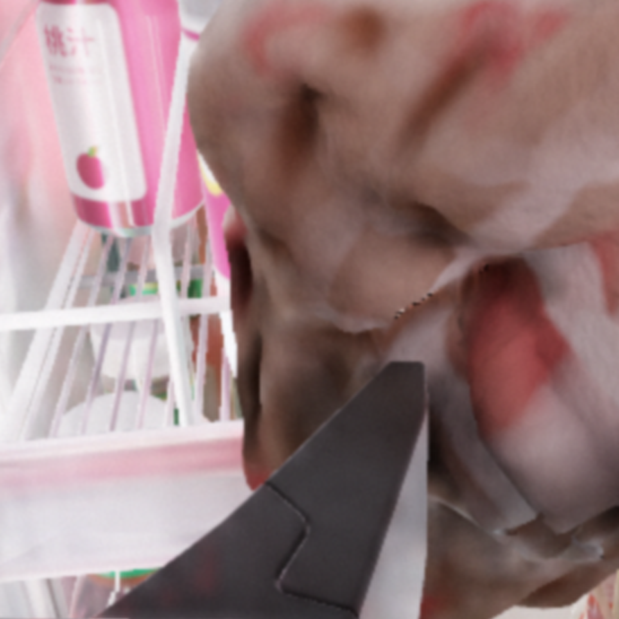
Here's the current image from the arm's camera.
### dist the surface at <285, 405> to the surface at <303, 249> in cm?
2.3 centimetres

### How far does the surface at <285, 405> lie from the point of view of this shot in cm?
11.8 centimetres

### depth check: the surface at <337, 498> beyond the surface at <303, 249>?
no

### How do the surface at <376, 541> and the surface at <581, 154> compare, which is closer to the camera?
the surface at <376, 541>

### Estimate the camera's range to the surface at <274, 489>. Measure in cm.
7.5 centimetres

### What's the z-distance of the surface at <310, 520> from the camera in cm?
7.0 centimetres

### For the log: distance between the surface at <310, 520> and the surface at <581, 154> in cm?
4.3 centimetres

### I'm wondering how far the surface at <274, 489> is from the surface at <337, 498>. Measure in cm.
0.5 centimetres

